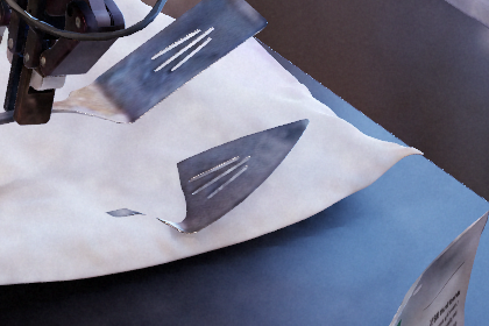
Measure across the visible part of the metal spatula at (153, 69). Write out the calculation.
True span: about 11.6 cm
Edges: (88, 115), (249, 4)
Span in the image = sqrt((249 - 88)^2 + (115 - 4)^2) = 196 px
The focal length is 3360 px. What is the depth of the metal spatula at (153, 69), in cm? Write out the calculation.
Distance from the camera = focal length * true span / span in the image = 3360 * 11.6 / 196 = 198.9 cm
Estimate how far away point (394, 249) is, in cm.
196.5
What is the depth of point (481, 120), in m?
2.919
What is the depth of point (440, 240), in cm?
197.7
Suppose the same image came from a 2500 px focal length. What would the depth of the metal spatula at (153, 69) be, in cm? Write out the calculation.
Distance from the camera = focal length * true span / span in the image = 2500 * 11.6 / 196 = 148.0 cm
